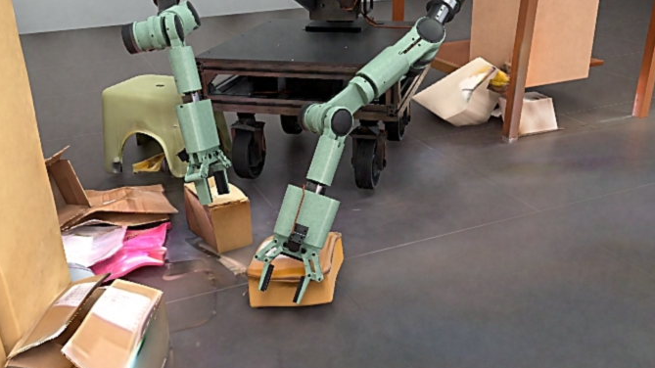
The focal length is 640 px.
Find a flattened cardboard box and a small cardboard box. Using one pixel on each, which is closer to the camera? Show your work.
Flattened cardboard box: pixel (140, 208), depth ≈ 155.8 cm
Small cardboard box: pixel (82, 329), depth ≈ 96.7 cm
Compare the depths: 96.7 < 155.8
Closer to the camera: small cardboard box
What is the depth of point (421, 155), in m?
1.983
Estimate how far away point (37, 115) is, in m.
2.480
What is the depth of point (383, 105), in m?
1.540
